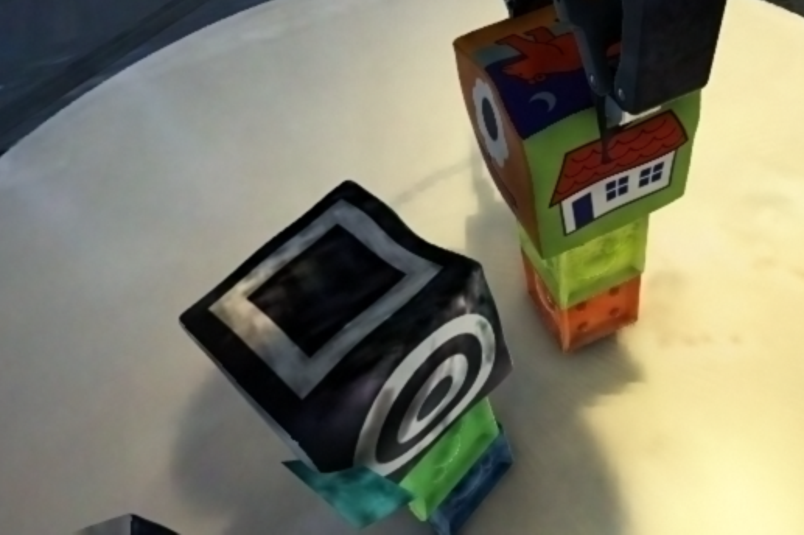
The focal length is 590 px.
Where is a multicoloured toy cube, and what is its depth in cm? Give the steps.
Pixel: (566, 207)
Edges: (541, 7), (633, 222)
Size in the image = sqrt((633 - 541)^2 + (222 - 7)^2) = 234 px
Actual size: about 10.5 cm
Depth = focal length * actual size / size in the image = 590 * 10.5 / 234 = 26.5 cm
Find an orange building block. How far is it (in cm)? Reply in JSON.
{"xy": [576, 321], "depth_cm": 35.7}
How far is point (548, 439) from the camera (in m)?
0.338
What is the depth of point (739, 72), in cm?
52.2
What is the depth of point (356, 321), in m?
0.181
